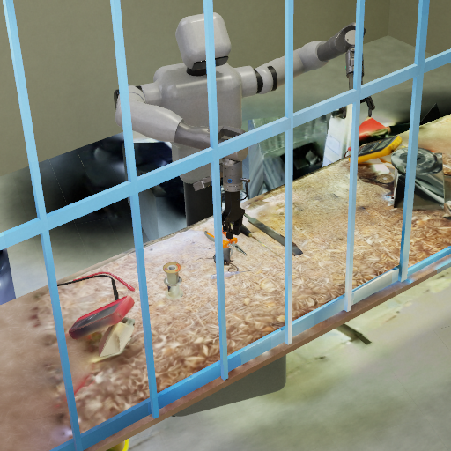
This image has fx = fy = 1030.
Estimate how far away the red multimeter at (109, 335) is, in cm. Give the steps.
Actual size ≈ 13.6 cm
Edge pixels: (97, 308), (117, 352)
Size in the image = √((117 - 97)² + (352 - 308)²) = 48 px
Distance from the camera = focal length · actual size / size in the image = 1030 · 13.6 / 48 = 291.8 cm
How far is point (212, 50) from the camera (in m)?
2.121
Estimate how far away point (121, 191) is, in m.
2.130
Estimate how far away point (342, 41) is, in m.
3.402
